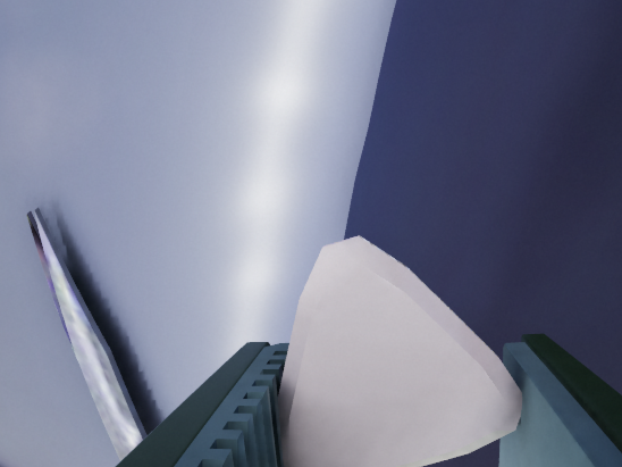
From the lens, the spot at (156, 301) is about 21cm away.
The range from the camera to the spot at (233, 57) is 15cm.
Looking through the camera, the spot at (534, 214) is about 14cm away.
